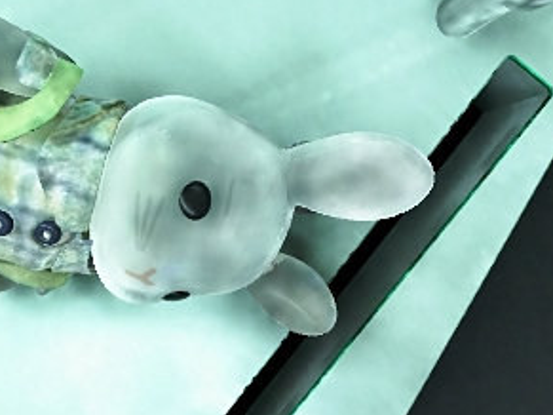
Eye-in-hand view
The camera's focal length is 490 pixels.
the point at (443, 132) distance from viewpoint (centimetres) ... 10.0
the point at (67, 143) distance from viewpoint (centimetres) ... 6.2
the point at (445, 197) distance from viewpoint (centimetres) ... 10.9
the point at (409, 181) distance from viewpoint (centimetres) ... 7.0
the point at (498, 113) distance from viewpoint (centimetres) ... 11.7
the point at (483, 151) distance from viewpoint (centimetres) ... 10.9
